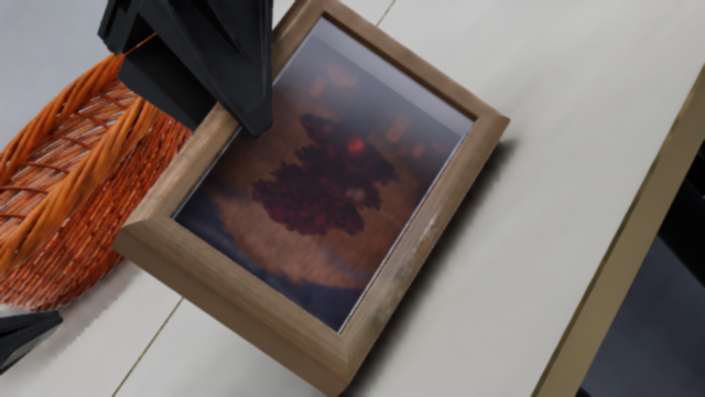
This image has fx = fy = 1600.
lens-to-spot at (674,226) distance - 1.31 meters
the spot at (559,130) or the spot at (647,281) in front - the spot at (559,130)
the spot at (84,12) distance from lens - 1.50 meters
the spot at (431,386) camera distance - 0.66 meters
the spot at (219,138) distance from viewpoint - 0.72 meters
sensor-to-spot at (67,111) distance - 1.31 meters
estimated 3D distance, the spot at (431,386) to the spot at (674,226) - 0.70 meters
